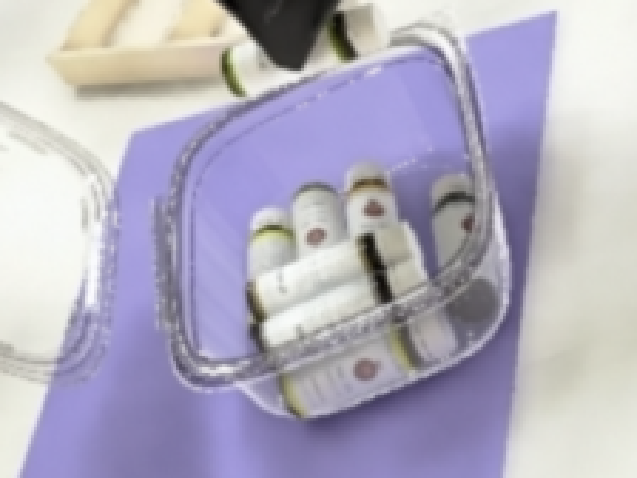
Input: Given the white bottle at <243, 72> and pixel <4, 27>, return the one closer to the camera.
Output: white bottle at <243, 72>
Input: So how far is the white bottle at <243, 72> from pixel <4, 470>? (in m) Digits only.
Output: 0.226
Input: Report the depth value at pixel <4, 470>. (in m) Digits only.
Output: 0.813
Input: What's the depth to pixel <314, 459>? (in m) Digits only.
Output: 0.713
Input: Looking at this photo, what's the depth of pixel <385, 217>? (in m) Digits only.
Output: 0.764
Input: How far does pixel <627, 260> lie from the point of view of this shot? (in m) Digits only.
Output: 0.706
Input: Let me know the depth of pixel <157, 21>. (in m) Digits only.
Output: 1.027
